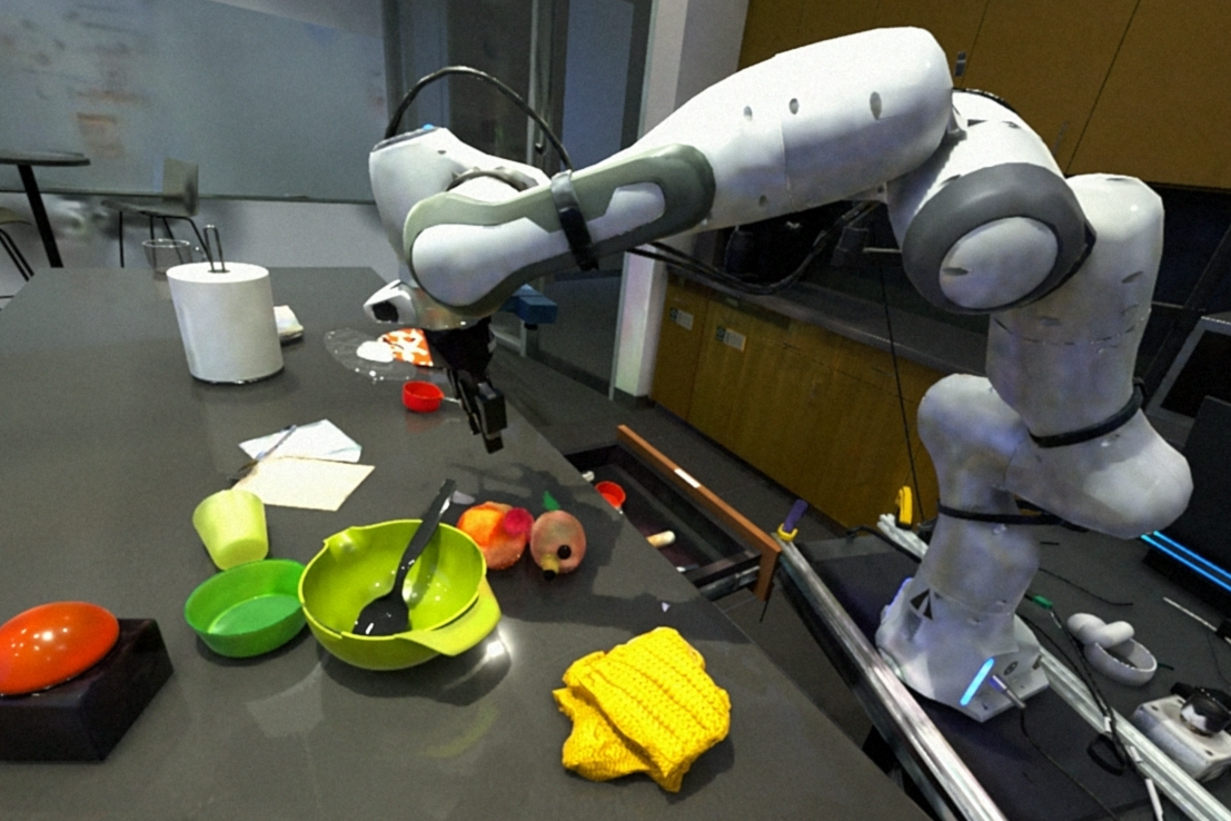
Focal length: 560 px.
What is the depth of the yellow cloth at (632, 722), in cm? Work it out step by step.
Real size ≈ 16.3 cm
Edge pixels: (562, 750), (721, 688)
Size in pixels = √((721 - 562)² + (750 - 688)²) = 171 px
Depth = focal length × real size / size in pixels = 560 × 16.3 / 171 = 53.4 cm
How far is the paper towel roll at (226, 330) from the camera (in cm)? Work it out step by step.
Real size ≈ 25.2 cm
Edge pixels: (216, 262), (235, 381)
Size in pixels = √((235 - 216)² + (381 - 262)²) = 121 px
Depth = focal length × real size / size in pixels = 560 × 25.2 / 121 = 116.6 cm
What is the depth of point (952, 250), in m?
0.374
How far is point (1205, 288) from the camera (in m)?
0.963
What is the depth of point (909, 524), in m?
1.030
